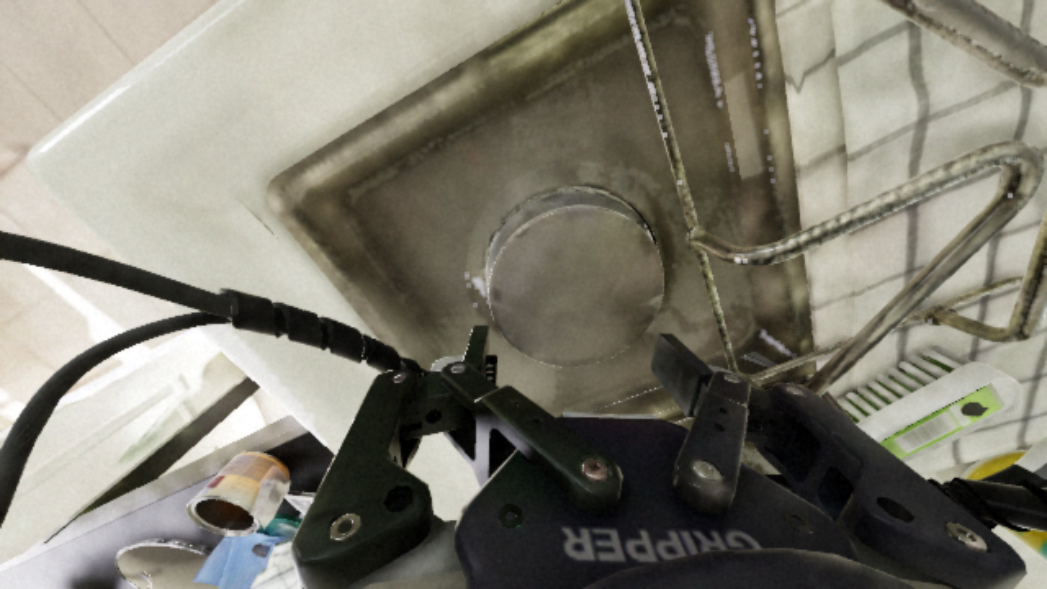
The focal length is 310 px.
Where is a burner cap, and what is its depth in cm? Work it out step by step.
Location: (557, 306)
Opposite edges: (489, 285), (663, 285)
Size in pixels = 663 − 489 = 174 px
Actual size ≈ 8.5 cm
Depth = focal length × actual size ÷ size in pixels = 310 × 8.5 ÷ 174 = 15.1 cm
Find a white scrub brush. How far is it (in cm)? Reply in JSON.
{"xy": [926, 393], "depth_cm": 16.4}
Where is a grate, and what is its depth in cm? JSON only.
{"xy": [895, 314], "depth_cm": 12.1}
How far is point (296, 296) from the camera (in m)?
0.159
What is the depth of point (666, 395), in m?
0.210
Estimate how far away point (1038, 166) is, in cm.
9.4
